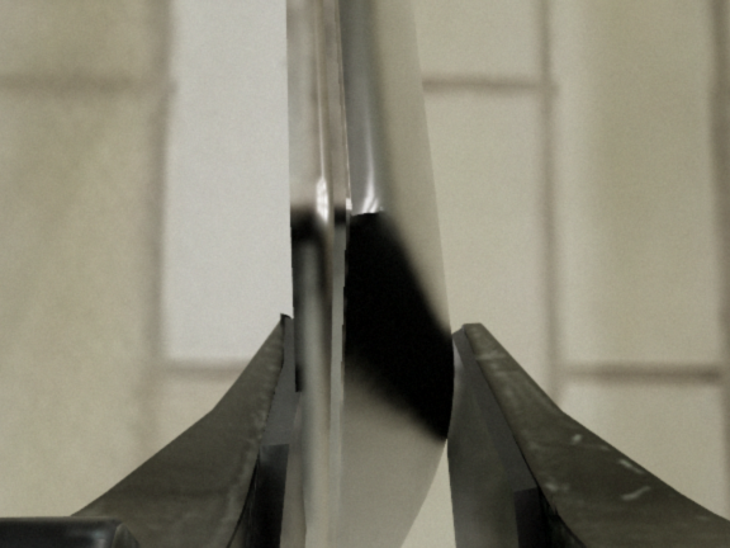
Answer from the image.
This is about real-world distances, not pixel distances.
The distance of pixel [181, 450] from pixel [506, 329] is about 11.5 inches.
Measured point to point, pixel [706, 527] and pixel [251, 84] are 12.9 inches apart.
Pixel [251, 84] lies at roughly 15.4 inches from the camera.
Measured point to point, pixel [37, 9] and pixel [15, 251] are 3.6 inches apart.
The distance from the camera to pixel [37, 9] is 15.3 inches.
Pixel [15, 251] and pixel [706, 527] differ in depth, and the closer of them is pixel [706, 527].
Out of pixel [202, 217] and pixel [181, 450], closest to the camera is pixel [181, 450].
